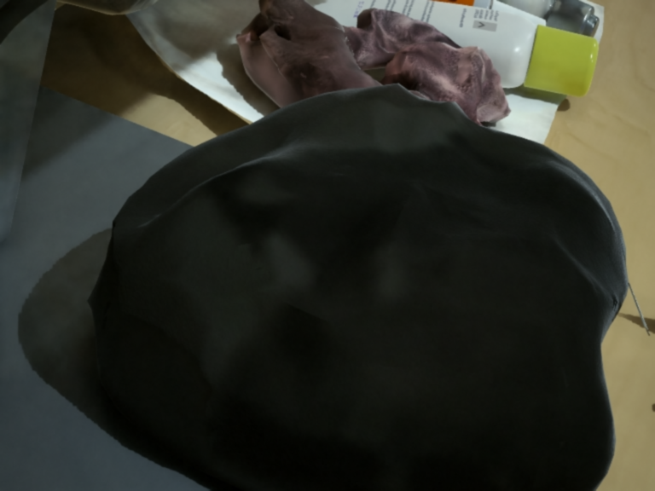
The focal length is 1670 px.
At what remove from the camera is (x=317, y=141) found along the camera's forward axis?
423mm

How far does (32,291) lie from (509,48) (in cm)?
26.4

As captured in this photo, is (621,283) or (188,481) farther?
(621,283)

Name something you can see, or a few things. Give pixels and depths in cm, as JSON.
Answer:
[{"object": "black cloth", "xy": [357, 253], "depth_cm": 38.5}]

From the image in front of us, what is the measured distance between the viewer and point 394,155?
0.42 metres

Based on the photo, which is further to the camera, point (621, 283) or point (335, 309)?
point (621, 283)

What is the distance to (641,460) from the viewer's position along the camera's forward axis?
0.46 metres

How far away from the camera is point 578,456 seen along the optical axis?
0.38 meters

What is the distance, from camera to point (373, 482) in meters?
0.37

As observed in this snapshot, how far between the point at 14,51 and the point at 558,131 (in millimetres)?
284

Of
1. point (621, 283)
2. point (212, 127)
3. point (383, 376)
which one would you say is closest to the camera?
point (383, 376)

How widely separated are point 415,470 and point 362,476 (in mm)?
12

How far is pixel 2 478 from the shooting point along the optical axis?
0.37m

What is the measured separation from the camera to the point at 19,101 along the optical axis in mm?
425

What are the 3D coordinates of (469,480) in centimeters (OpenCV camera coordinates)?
(3.1, 5.2, 37.0)

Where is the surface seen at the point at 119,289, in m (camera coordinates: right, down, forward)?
(-0.048, 0.010, 0.389)

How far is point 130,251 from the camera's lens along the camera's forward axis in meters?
0.39

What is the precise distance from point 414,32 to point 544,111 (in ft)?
0.20
